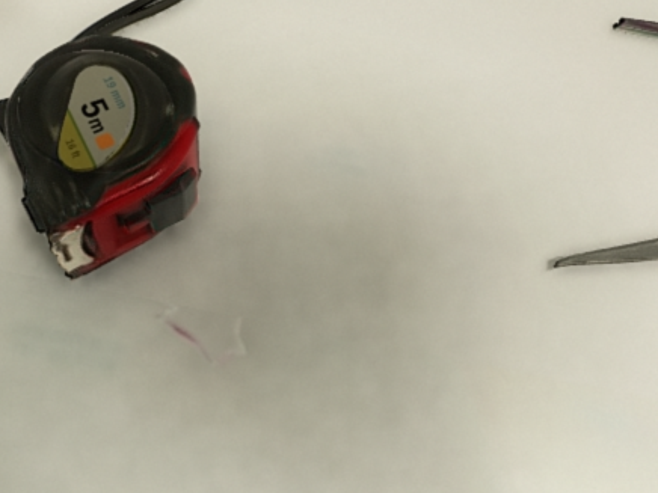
Question: distance from camera to the surface at <359, 249>?
Answer: 0.221m

Question: Not the pixel distance, the real one: how far is the surface at <359, 249> from the surface at <172, 150>?
Answer: 0.090m

Question: what depth is the surface at <637, 344> at
Answer: 0.244m

